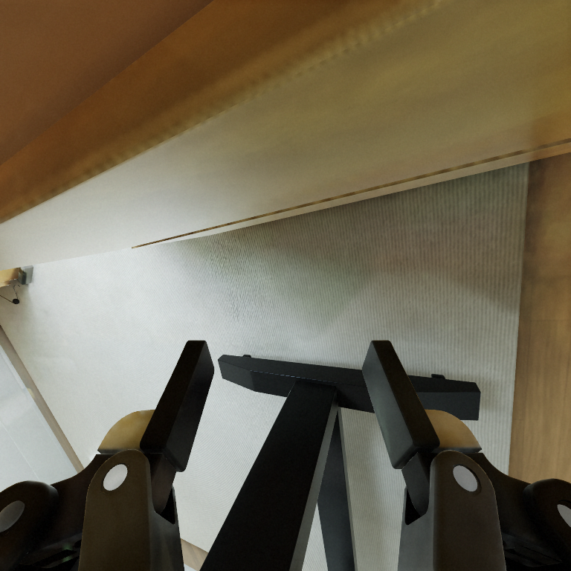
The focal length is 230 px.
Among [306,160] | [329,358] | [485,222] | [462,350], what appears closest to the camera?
[306,160]

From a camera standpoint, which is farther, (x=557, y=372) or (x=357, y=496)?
(x=357, y=496)

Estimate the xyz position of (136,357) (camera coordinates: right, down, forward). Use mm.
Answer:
(-642, 309, 973)

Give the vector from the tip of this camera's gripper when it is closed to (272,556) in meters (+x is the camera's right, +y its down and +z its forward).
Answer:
(-0.016, 0.285, 0.157)

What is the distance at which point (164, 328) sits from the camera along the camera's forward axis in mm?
839

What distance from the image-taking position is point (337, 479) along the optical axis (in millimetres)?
592

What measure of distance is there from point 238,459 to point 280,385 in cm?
62.0

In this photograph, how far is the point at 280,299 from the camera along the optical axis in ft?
2.02

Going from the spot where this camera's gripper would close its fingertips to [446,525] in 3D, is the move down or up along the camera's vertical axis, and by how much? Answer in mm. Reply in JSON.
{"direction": "down", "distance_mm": 23}

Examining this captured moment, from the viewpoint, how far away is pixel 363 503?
745mm

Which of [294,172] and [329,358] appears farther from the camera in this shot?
[329,358]

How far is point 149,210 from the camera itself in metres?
0.09

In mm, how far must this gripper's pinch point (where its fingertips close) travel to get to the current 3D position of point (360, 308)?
477

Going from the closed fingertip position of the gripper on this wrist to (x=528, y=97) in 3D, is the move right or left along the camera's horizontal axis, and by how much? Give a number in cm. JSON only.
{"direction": "right", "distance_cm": 5.7}

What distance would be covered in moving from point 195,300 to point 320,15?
0.77 meters

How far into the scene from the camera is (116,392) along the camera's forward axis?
114.6cm

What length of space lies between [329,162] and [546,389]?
0.69 meters

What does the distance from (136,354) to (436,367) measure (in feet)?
3.57

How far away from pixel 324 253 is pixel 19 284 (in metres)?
1.59

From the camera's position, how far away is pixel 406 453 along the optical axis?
6.4cm

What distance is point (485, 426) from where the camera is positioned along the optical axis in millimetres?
520

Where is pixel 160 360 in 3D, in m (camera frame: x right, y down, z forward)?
(-0.508, 0.306, 0.916)

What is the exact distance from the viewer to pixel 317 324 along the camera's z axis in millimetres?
597

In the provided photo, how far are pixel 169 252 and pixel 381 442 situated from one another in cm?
84.2

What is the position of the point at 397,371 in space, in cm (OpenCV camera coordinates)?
(3.8, 2.9, 7.7)

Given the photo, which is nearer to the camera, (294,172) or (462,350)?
(294,172)

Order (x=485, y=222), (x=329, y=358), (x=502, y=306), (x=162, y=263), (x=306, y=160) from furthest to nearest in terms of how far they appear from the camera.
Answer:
(x=162, y=263) > (x=329, y=358) > (x=502, y=306) > (x=485, y=222) > (x=306, y=160)
